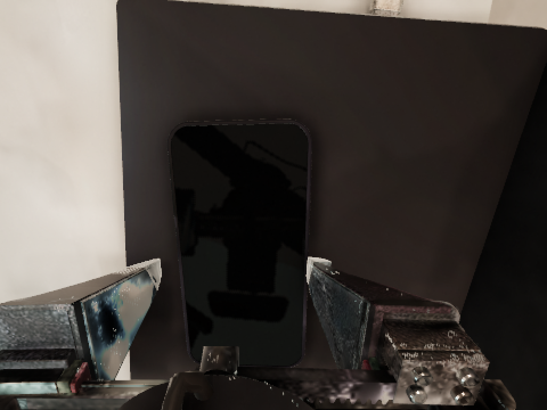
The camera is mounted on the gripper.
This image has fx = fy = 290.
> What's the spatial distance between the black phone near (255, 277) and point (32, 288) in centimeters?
17.6 centimeters
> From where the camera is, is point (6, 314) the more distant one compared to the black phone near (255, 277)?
no
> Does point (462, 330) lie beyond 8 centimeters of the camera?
yes
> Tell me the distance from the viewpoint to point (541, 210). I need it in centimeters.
16.7 centimeters
